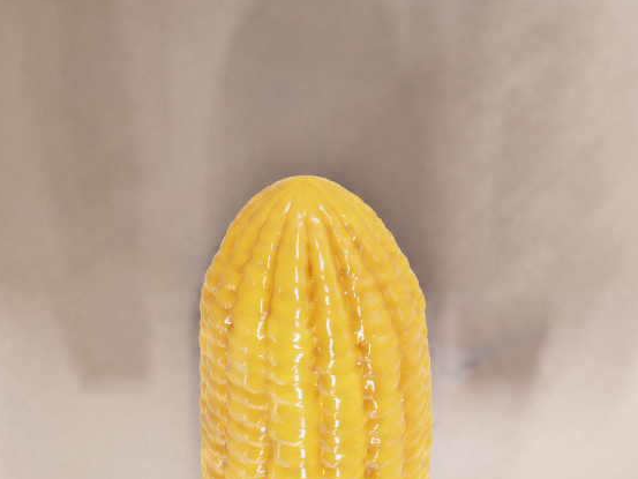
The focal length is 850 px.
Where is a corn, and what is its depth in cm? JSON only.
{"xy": [346, 307], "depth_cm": 12.8}
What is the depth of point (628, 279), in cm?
16.9
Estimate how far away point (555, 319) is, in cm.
17.4
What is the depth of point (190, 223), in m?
0.16
